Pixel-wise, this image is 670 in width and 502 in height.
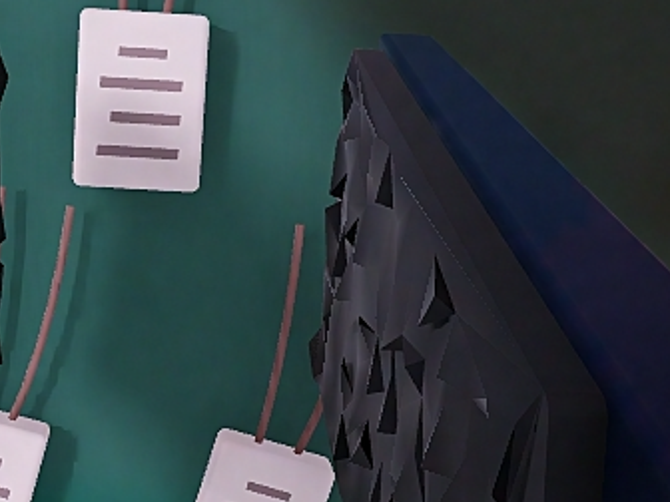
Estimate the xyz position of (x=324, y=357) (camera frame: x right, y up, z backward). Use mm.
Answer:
(-1, -8, -94)

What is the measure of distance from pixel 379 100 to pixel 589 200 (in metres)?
0.02

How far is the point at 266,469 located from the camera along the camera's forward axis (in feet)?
0.37

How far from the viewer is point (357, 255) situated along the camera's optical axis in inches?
3.06

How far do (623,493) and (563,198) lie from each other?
0.02m

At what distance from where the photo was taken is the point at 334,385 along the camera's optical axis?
0.285ft

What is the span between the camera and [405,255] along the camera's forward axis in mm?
65

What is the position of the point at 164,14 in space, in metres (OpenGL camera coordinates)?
(-0.014, 0.019, -0.107)

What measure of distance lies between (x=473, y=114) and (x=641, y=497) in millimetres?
35

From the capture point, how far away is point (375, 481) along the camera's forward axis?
70mm

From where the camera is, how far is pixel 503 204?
5.9cm

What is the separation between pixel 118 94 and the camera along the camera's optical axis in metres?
0.11

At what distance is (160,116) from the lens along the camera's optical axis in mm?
108

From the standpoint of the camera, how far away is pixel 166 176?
0.11m

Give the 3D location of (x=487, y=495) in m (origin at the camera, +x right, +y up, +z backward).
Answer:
(0.006, -0.009, -0.050)
